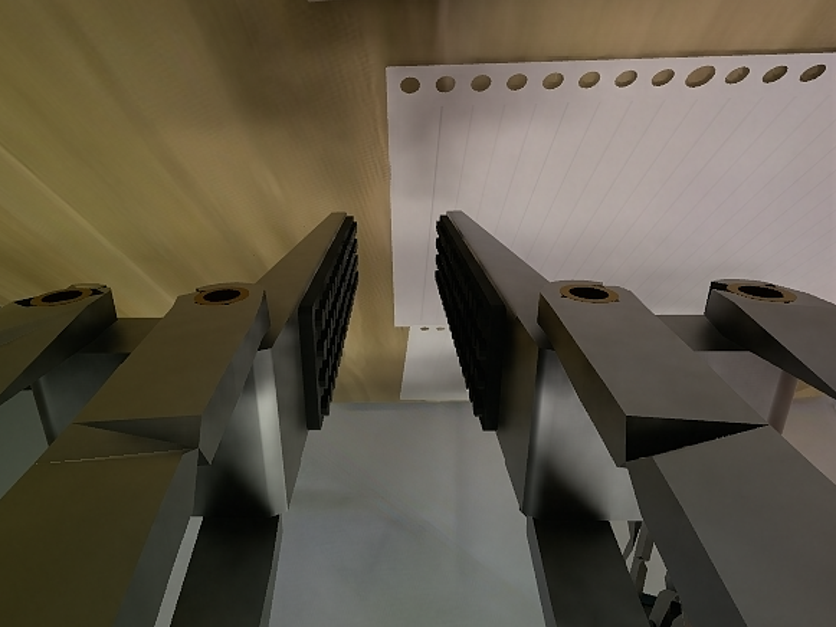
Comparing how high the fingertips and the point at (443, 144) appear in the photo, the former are lower.
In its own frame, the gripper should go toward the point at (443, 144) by 0.6 inches to the right and 1.1 inches up.
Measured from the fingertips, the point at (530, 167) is 2.3 inches away.
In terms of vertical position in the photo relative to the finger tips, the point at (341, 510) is further down.
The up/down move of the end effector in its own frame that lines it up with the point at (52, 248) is 0.7 inches down.
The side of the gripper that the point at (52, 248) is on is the left.
